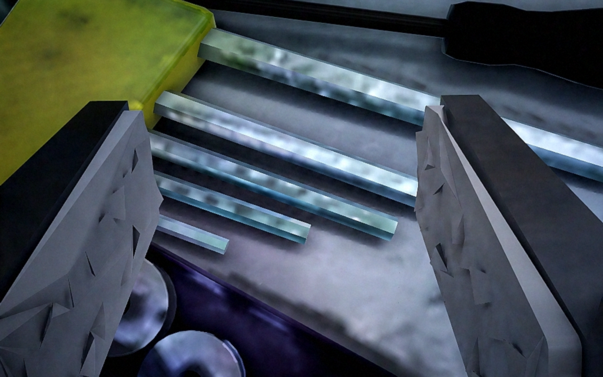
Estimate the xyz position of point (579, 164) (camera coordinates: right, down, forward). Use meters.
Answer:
(0.056, -0.005, 0.118)

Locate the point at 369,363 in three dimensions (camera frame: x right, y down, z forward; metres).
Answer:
(0.014, 0.037, 0.123)

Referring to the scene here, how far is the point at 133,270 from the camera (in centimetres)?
6.3

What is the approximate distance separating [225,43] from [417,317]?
68mm

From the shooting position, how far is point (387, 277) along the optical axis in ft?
0.39

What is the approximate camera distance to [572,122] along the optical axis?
12.7 cm

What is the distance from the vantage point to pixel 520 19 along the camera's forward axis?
0.12m

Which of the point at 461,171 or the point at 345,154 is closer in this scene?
the point at 461,171

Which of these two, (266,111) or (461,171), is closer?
(461,171)

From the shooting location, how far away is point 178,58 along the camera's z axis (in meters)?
0.12

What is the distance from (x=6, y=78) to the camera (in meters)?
0.11

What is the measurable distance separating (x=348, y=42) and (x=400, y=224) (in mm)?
43

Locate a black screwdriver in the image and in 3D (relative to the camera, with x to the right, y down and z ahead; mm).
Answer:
(570, 49), at (53, -27, 115)

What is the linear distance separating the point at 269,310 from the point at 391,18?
6.7 cm

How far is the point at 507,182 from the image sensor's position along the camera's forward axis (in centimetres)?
5.0

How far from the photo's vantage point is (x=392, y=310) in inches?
4.66

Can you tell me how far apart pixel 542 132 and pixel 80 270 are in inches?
3.90
